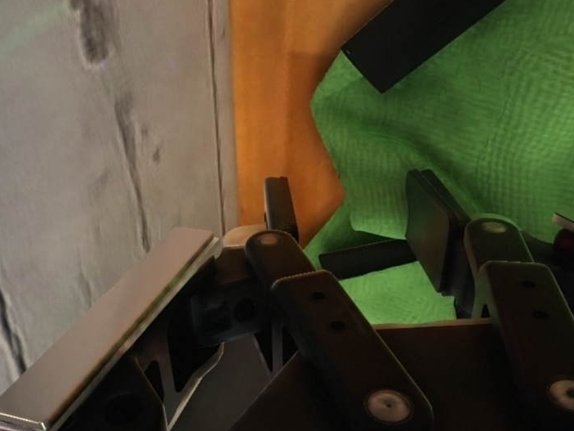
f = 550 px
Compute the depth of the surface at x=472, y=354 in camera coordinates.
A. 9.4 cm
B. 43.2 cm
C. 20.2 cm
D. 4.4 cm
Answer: A. 9.4 cm
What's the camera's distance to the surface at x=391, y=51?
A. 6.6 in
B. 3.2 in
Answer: A. 6.6 in
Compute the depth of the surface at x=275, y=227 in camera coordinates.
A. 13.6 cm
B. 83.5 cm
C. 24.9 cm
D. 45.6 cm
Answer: A. 13.6 cm
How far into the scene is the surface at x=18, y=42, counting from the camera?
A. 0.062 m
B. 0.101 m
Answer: B. 0.101 m
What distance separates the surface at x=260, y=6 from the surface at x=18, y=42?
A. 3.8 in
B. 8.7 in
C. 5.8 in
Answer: A. 3.8 in
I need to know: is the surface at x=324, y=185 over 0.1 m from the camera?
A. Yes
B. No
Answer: A. Yes
